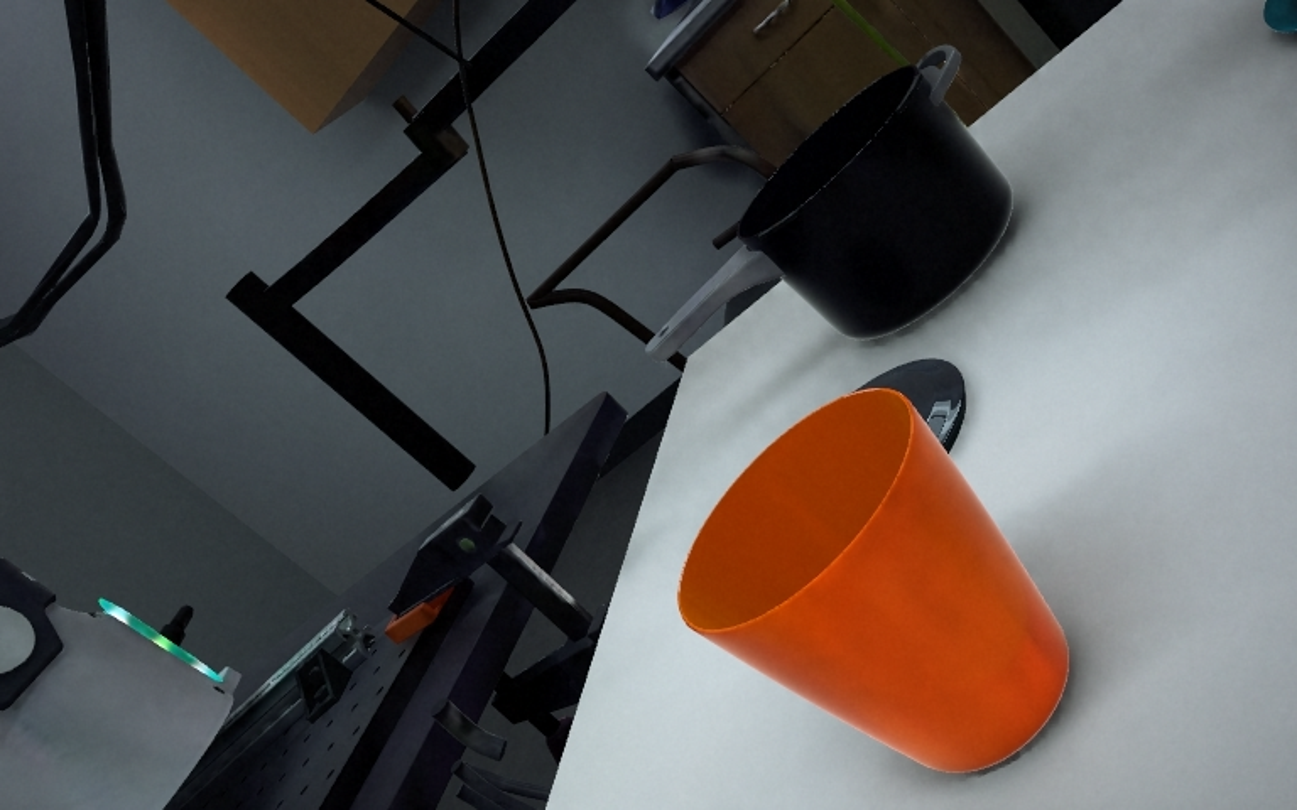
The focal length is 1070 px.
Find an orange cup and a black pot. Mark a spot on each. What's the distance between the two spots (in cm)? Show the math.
Orange cup: at (914, 628), depth ≈ 24.0 cm
Black pot: at (922, 223), depth ≈ 47.2 cm
Gap in the image plane ≈ 14.4 cm
Depth gap = 47.2 - 24.0 = 23.2 cm
Distance = √(gap in the image plane² + depth gap²) = √(14.4² + 23.2²) = 27.3 cm
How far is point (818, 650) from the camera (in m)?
0.242
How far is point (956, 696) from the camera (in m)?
0.251
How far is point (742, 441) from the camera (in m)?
0.567
